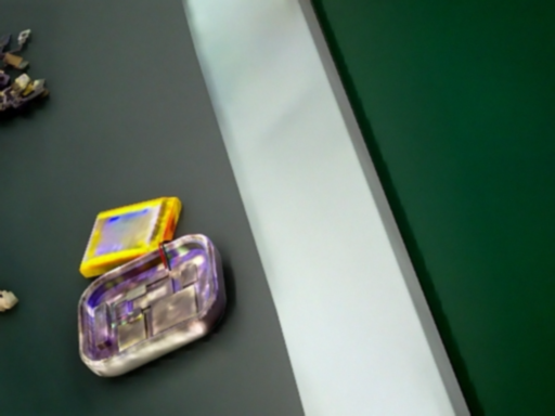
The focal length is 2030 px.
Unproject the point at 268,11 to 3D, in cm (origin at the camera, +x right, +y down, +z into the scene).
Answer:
(-0.3, -7.0, 72.8)

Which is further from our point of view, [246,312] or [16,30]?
[16,30]

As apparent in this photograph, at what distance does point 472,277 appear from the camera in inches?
24.13

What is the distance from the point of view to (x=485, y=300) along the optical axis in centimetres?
60.4

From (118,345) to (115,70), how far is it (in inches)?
6.06

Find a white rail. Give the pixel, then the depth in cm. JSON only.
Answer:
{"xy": [349, 272], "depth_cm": 61.1}

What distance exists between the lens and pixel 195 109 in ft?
2.330

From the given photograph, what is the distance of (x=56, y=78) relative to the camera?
0.770 metres

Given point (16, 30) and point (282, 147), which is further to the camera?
point (16, 30)

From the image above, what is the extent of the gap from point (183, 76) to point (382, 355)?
18.4 centimetres

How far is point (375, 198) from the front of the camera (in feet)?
2.077

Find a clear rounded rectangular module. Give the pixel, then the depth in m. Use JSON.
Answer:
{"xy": [196, 296], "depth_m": 0.630}

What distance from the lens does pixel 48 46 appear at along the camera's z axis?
0.789 meters

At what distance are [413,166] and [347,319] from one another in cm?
8.2

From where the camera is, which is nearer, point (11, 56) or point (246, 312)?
point (246, 312)

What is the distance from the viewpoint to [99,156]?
0.720m

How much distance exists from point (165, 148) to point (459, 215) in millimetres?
120

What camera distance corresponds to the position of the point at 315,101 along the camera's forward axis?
67.8 cm

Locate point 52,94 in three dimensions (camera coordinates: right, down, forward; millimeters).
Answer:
(-84, -43, 764)
